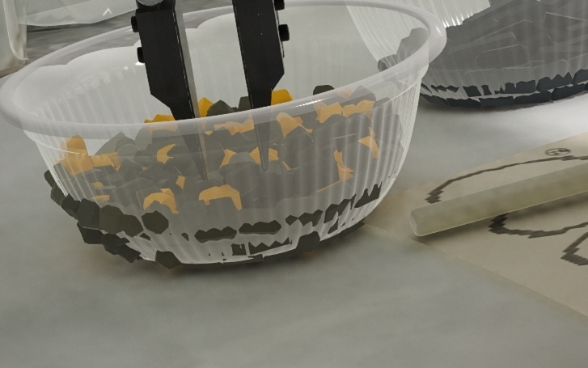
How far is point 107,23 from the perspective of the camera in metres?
1.062

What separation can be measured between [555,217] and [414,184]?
0.240ft

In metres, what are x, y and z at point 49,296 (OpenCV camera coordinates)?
(-0.077, 0.035, 0.709)

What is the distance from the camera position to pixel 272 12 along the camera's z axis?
0.668 m

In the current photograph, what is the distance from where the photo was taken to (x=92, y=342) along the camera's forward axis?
0.665 m

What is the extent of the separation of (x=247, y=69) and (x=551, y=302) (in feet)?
0.377

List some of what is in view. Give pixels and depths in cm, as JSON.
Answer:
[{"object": "clear bowl", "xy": [124, 170], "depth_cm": 68.6}]

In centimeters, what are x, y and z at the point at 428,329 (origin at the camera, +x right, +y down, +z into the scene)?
(3.8, 4.1, 63.6)

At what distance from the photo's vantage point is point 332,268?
695mm

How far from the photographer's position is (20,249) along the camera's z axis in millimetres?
758

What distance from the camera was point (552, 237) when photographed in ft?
2.249

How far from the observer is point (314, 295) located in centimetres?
67.5

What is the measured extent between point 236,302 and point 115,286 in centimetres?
4.9

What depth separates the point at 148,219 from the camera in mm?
693
